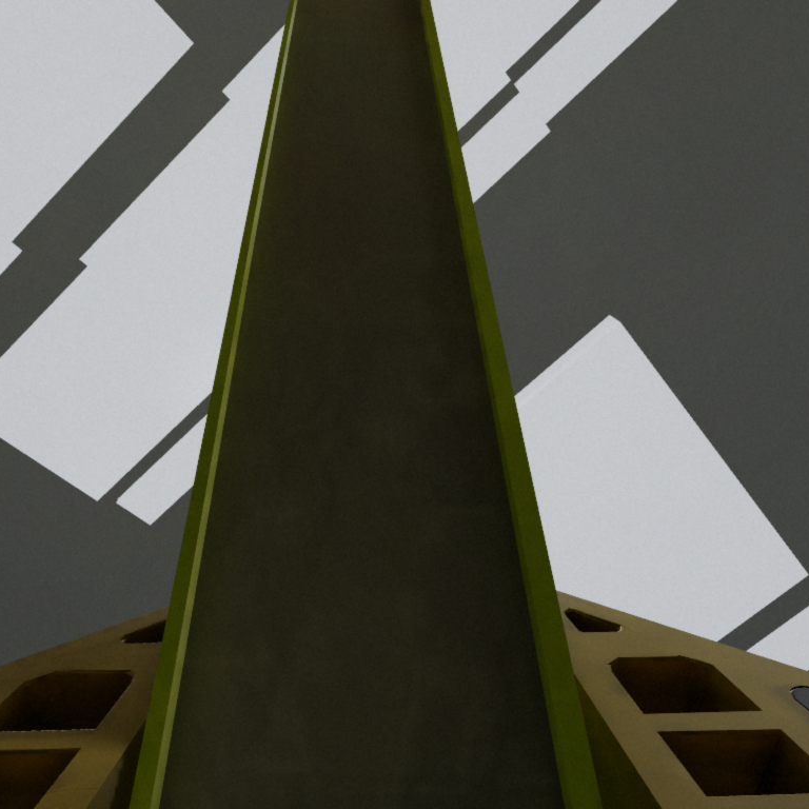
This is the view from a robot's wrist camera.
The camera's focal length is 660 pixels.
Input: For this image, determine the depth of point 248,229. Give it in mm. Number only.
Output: 106
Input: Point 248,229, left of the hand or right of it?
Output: left
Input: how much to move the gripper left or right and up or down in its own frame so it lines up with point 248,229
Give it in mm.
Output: left: 20 and up: 47
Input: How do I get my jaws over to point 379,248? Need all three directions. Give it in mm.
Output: right: 1, up: 43 and forward: 40
